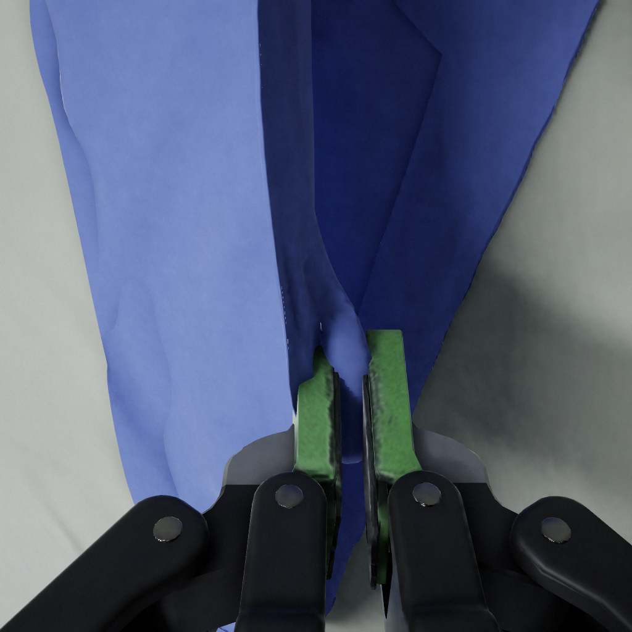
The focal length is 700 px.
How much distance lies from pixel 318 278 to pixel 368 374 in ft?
0.070

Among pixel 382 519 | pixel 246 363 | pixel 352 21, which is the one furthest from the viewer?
pixel 246 363

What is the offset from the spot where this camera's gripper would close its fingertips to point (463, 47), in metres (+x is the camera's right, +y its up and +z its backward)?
(0.039, 0.094, -0.063)

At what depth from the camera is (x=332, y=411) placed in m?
0.128

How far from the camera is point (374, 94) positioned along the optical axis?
0.238 meters

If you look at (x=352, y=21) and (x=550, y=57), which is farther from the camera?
(x=352, y=21)

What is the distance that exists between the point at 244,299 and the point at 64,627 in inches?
7.92

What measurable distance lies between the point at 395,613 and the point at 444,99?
0.559ft

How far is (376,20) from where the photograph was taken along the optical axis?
22.5 cm

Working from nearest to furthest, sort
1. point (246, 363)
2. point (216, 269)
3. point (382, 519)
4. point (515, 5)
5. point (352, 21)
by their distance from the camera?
point (382, 519) < point (515, 5) < point (352, 21) < point (216, 269) < point (246, 363)

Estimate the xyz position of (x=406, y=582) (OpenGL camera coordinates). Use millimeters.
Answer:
(13, -38, -100)

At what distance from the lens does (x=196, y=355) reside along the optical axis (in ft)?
1.093

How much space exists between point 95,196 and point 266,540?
0.828 feet

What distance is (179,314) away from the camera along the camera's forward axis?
0.330 metres

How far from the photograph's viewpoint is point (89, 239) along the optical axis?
33.8cm

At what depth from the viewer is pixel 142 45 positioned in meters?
0.252

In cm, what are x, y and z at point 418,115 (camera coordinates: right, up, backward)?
(3.4, 6.7, -23.6)

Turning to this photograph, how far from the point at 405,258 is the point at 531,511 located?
164 millimetres

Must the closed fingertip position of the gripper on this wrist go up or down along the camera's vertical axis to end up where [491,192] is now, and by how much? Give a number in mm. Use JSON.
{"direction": "up", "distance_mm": 53}

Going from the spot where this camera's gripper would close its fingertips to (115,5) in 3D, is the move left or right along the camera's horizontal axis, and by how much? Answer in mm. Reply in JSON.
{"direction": "left", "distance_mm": 79}

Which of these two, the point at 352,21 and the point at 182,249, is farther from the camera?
the point at 182,249

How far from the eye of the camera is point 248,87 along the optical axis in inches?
9.26

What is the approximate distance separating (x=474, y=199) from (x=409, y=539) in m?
0.159

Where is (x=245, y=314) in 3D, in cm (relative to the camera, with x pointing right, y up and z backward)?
(-2.9, 0.1, -29.5)

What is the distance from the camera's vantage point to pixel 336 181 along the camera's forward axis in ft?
0.854

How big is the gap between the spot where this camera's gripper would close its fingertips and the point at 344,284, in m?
0.135

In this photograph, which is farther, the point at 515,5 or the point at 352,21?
the point at 352,21
